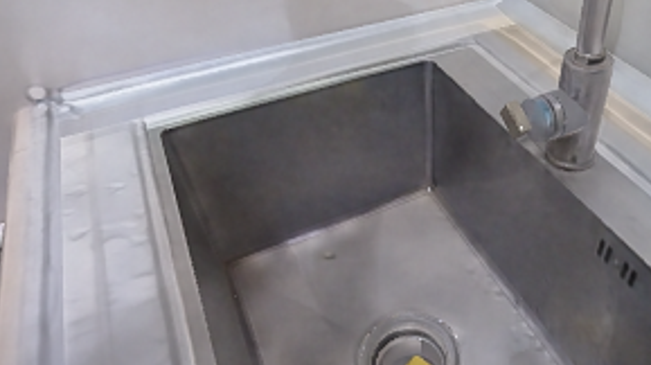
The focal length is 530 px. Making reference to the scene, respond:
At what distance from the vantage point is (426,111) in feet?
2.216

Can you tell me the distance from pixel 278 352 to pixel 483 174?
300 millimetres

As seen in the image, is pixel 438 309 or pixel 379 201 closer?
pixel 438 309

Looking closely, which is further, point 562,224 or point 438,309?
point 438,309

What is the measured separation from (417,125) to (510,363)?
315mm

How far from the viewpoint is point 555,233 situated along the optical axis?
1.572 feet

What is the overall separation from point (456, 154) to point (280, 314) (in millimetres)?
282

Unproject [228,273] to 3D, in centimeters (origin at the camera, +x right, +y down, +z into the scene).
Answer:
(-11.0, 11.2, 70.3)

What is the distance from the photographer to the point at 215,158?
24.56 inches

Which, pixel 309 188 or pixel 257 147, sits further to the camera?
pixel 309 188

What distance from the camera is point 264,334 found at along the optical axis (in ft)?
2.078

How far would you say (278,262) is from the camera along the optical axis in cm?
70.8

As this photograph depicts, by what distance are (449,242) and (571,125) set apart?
0.304 meters

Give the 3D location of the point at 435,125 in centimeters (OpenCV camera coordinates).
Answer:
(14.6, -7.5, 67.9)

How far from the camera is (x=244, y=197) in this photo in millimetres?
667

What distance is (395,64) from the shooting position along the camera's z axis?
631mm

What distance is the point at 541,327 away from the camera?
22.06 inches
